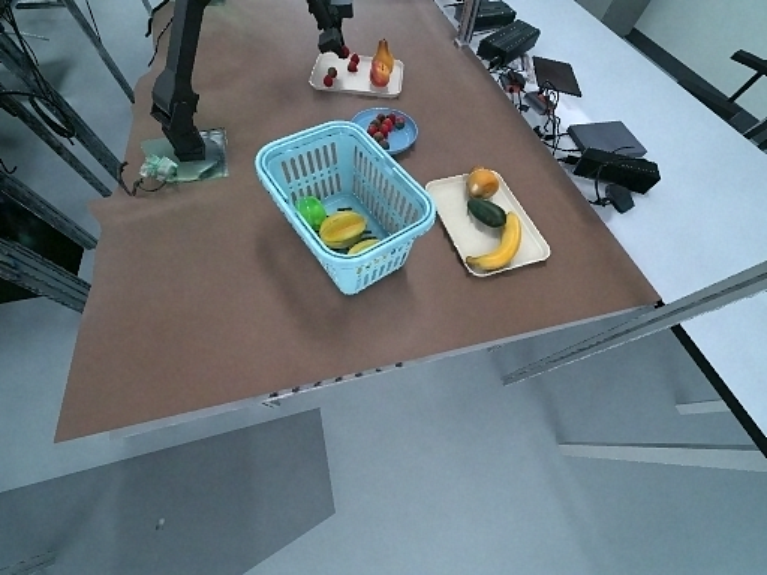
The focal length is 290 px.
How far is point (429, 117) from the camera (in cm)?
92.8
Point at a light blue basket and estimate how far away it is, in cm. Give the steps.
Pixel: (303, 143)
Opposite edges: (302, 131), (401, 264)
Size in pixels = sqrt((401 - 302)^2 + (264 - 131)^2) = 166 px
Physical size ≈ 33.4 cm
Distance from the camera = focal length * physical size / size in pixels = 290 * 33.4 / 166 = 58.3 cm
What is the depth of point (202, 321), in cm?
56.8
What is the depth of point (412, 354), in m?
0.565
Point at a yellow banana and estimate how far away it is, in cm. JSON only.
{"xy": [513, 222], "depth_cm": 68.2}
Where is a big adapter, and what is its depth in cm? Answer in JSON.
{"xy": [638, 178], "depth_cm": 78.7}
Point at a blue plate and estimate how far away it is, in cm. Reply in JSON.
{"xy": [403, 135], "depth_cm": 86.8}
